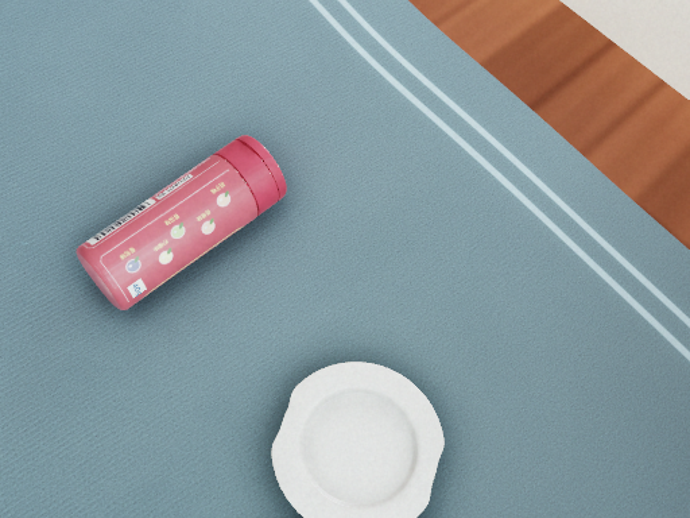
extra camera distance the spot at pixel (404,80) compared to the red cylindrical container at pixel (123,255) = 9 cm.
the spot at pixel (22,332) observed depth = 33 cm.
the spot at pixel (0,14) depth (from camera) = 40 cm.
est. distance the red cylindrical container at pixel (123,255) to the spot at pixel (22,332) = 6 cm.
